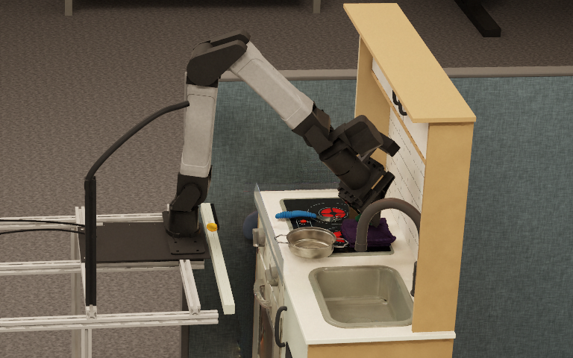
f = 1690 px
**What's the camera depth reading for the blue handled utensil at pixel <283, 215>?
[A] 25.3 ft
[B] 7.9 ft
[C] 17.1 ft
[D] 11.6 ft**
D

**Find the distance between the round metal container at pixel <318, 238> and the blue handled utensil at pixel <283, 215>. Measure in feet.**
0.4 ft

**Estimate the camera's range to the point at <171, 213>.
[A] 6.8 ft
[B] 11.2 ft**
B

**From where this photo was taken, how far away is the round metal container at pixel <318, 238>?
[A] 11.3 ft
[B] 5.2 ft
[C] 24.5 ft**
A

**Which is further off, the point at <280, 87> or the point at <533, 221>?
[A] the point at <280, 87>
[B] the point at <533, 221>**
B

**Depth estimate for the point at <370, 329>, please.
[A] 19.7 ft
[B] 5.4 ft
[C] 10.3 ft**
C

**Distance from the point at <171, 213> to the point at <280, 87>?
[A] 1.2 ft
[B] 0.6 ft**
A

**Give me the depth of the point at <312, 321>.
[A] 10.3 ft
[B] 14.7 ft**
A

